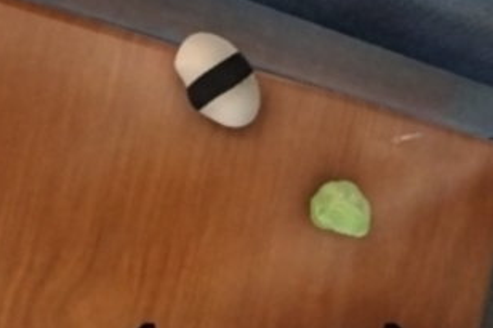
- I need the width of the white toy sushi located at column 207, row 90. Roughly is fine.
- 4 centimeters.
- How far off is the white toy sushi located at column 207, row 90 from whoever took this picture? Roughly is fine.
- 14 centimeters.
